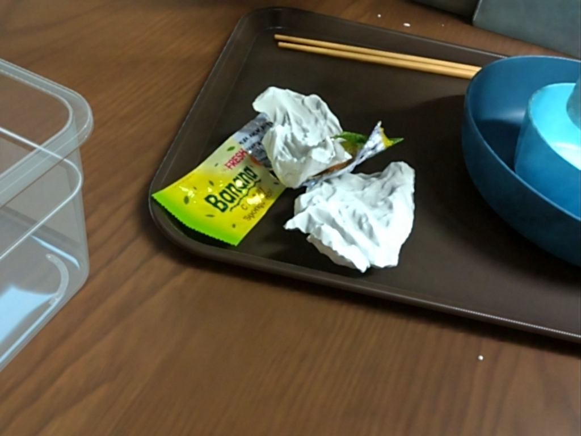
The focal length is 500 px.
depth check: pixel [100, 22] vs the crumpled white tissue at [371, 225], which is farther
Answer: pixel [100, 22]
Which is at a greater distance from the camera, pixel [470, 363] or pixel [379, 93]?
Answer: pixel [379, 93]
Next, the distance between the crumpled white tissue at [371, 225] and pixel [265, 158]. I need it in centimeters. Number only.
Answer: 8.8
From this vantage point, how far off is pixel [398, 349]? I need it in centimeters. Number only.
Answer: 26.0
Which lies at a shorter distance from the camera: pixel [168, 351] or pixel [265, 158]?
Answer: pixel [168, 351]
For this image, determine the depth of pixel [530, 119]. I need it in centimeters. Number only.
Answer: 32.4
